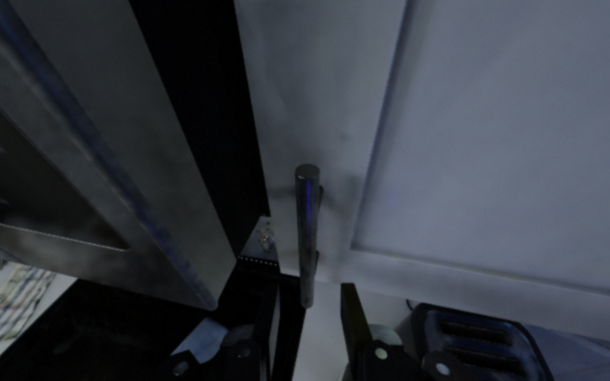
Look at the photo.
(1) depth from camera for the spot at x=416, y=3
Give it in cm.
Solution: 8.1cm.
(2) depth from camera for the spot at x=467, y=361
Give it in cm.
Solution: 46.9cm.
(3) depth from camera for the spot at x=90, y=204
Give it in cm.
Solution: 8.0cm.
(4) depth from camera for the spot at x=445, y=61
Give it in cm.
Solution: 9.1cm.
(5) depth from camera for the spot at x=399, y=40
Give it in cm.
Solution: 9.0cm.
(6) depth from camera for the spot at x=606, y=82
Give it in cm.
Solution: 8.4cm.
